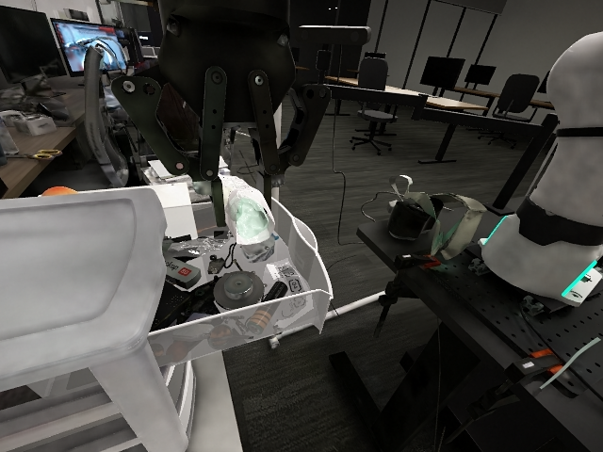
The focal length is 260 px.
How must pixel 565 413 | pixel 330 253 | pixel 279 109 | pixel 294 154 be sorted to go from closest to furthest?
pixel 294 154, pixel 565 413, pixel 279 109, pixel 330 253

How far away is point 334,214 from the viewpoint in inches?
84.67

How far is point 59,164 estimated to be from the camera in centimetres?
123.3

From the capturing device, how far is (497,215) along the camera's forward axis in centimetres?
80.3

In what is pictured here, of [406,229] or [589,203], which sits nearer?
[589,203]

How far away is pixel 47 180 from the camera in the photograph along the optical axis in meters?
1.164

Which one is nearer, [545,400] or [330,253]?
[545,400]

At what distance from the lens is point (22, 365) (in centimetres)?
11.1

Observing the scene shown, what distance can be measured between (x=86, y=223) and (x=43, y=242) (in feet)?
0.096

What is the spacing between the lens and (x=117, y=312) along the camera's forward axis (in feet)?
0.453

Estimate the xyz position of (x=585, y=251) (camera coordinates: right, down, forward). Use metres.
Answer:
(0.452, 0.041, 0.422)

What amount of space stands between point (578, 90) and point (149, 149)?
5.692 ft

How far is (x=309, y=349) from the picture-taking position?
3.753ft

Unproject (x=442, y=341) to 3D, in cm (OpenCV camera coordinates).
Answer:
(29.9, 24.6, 55.5)

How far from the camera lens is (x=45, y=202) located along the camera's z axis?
21.6 centimetres

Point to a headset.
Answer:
(417, 222)

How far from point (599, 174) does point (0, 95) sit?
2.203 metres

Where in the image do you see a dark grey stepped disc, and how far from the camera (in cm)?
(236,297), 21.5 cm

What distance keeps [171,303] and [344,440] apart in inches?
39.45
